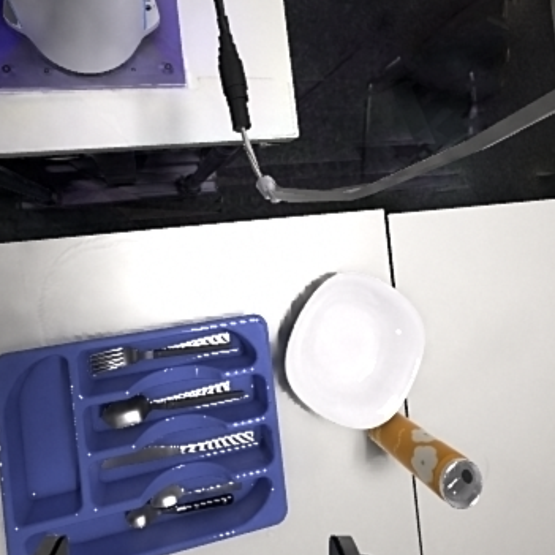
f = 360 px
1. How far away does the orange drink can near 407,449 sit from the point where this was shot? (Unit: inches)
about 21.7in
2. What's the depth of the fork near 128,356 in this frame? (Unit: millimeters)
about 478mm
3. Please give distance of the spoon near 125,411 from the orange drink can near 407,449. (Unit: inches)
about 14.8in
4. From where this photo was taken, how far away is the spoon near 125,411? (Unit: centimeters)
about 48.3cm
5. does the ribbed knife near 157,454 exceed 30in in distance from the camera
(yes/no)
no
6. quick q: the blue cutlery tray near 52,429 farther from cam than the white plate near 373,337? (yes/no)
no
